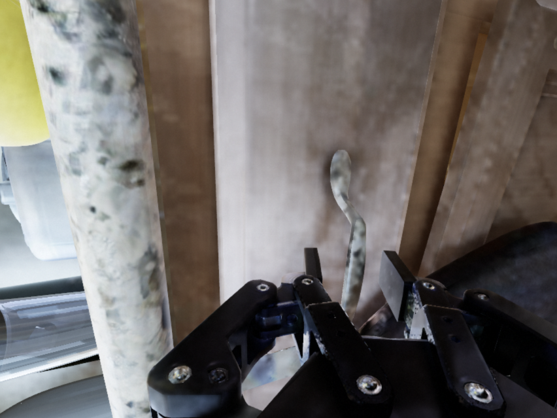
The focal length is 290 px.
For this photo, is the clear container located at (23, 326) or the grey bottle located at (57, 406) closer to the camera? The clear container
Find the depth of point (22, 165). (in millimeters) 346 mm
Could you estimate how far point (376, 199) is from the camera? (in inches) 7.4 in
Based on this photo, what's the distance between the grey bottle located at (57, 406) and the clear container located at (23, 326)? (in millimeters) 216 mm
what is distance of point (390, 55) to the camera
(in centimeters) 16.1 cm
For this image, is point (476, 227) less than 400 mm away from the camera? Yep
